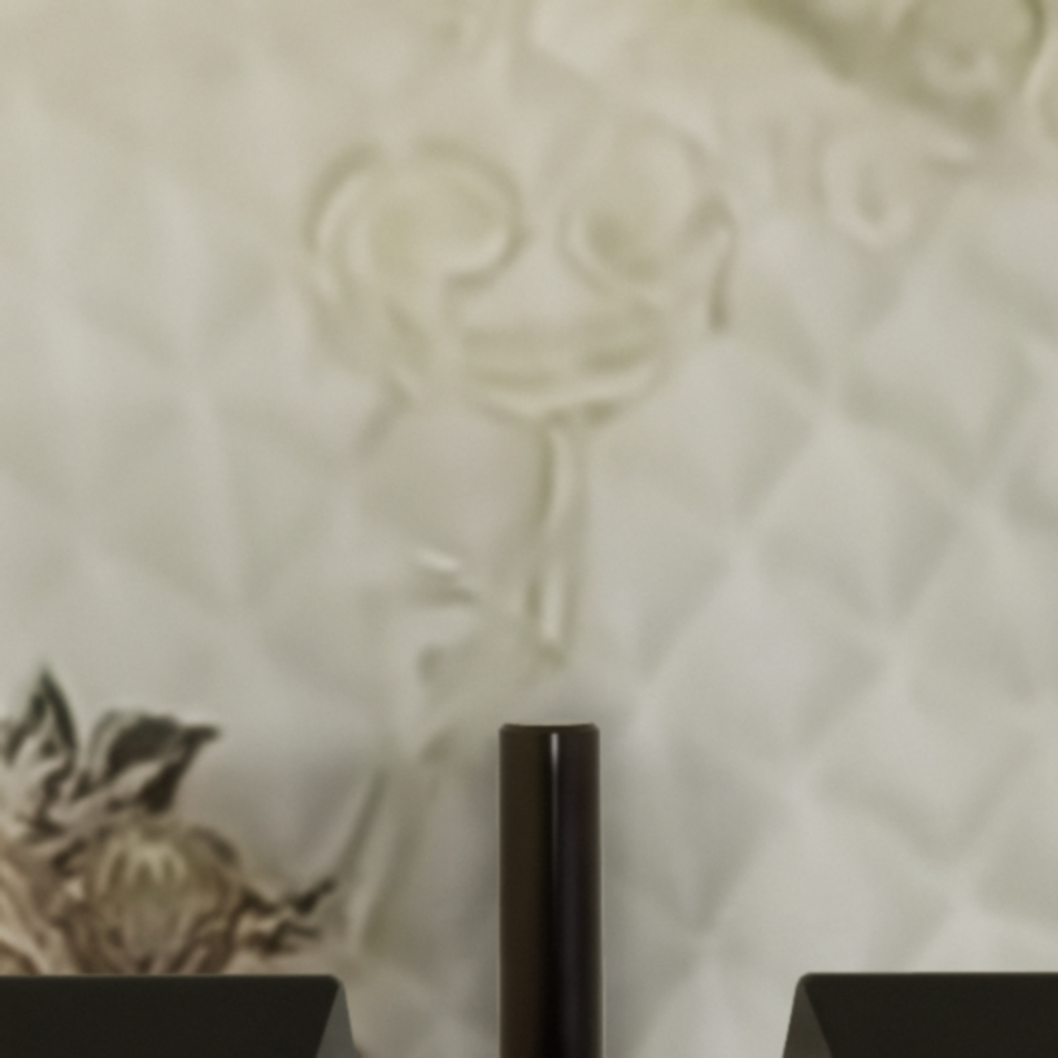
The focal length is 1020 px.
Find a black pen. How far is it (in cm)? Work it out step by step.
Position in the image: (557, 797)
Edges: (498, 888), (603, 888)
Size in the image = 603 − 498 = 105 px
True size ≈ 1.5 cm
Distance = focal length × true size / size in the image = 1020 × 1.5 / 105 = 14.6 cm
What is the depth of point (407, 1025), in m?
0.164
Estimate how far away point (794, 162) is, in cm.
18.2
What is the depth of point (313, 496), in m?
0.175
